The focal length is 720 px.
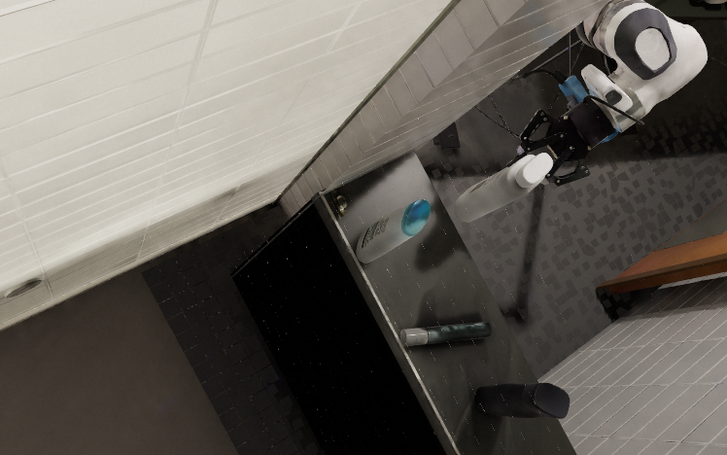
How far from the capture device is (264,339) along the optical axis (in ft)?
6.88

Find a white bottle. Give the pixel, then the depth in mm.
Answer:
[481,205], 1264 mm

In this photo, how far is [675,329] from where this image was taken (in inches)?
83.72

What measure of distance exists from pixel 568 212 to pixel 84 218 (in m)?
1.81

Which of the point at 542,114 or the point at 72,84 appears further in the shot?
the point at 542,114

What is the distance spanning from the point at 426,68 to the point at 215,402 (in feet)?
3.91

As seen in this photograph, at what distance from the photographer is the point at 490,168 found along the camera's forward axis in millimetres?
2502

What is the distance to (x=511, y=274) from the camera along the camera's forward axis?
2.44 m

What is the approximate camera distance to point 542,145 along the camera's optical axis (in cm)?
119.4

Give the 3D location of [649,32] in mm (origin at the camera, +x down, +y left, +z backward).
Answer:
(-291, -428, -1072)

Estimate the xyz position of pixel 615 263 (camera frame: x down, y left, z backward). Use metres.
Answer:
(0.132, -0.915, -2.599)

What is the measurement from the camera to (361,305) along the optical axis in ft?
4.39

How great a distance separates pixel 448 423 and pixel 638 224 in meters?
1.70

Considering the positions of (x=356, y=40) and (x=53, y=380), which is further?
(x=53, y=380)

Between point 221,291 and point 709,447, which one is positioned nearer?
point 709,447

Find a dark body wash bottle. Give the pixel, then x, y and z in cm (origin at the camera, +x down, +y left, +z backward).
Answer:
(522, 404), at (28.3, -25.4, -114.4)

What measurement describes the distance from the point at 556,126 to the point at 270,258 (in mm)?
775

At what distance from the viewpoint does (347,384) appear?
161.6 cm

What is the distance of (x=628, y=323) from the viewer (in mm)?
2434
